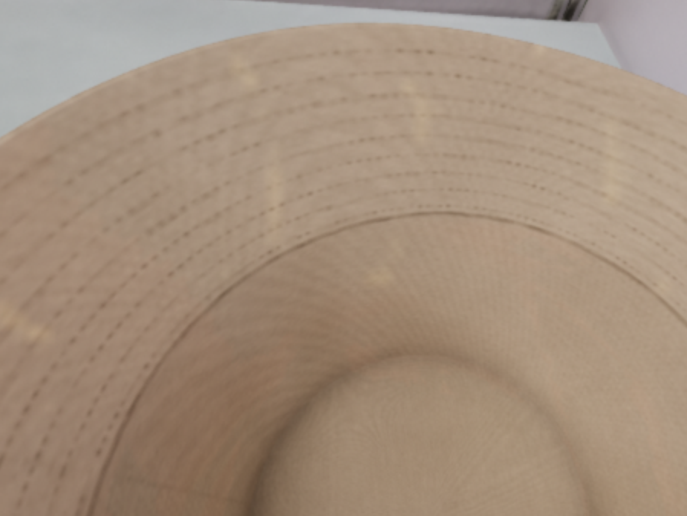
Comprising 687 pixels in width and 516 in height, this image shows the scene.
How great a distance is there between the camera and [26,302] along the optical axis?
0.108 m

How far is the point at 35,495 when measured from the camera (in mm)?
104

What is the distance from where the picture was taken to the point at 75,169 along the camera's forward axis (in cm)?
11.3

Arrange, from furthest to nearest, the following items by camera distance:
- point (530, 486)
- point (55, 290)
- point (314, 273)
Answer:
point (530, 486)
point (314, 273)
point (55, 290)

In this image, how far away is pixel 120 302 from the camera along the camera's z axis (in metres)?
0.121

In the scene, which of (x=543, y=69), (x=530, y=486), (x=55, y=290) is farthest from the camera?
(x=530, y=486)

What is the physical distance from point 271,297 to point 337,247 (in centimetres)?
2.5

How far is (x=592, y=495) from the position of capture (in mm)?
178

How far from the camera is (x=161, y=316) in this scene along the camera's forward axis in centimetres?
12.8

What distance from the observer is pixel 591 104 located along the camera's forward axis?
13.6cm

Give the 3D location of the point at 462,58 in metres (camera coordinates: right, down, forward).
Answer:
(0.035, -0.056, 0.136)

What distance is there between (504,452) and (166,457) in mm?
132

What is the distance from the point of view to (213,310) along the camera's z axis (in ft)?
0.451

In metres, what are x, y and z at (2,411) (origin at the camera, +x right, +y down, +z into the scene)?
(-0.063, 0.030, 0.104)

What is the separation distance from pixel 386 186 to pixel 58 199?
8.0 cm

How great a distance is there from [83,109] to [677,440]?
196 millimetres

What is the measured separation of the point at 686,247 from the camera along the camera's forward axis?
135mm

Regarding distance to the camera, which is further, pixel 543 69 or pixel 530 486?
pixel 530 486

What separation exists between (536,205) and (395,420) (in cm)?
10.7

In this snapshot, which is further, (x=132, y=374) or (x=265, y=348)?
(x=265, y=348)

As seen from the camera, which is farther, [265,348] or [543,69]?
[265,348]

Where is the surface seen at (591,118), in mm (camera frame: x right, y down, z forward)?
(76, -43, 137)

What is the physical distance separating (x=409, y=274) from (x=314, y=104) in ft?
0.225
